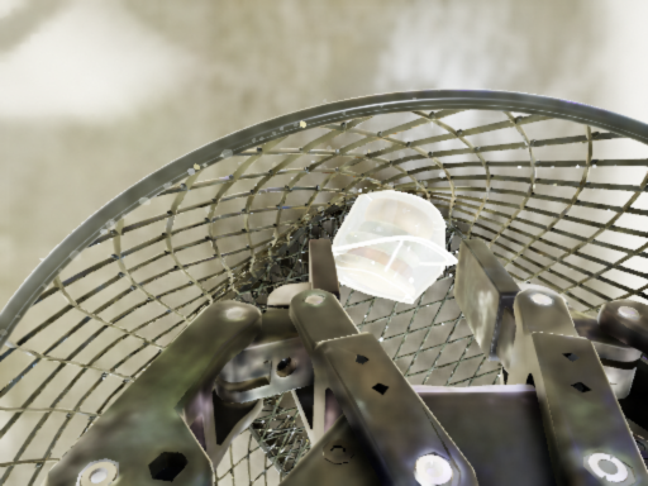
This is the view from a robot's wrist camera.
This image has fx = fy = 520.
Which of the black basket located at 451,106 or the spot at 8,485 is the shorter distance from the camera?
black basket located at 451,106

Find the depth of the clear plastic container located at 387,224. (Unit: mm) Just the number.
156

How much distance separates the camera from the spot at 31,461? (Unit: mm) Just the number.
104

Work out how far the spot at 168,325 is from the camera's viewpoint. (Unit: mm) Just the number.
195

the depth at the spot at 105,253? (Unit: mm) Just the number.
188

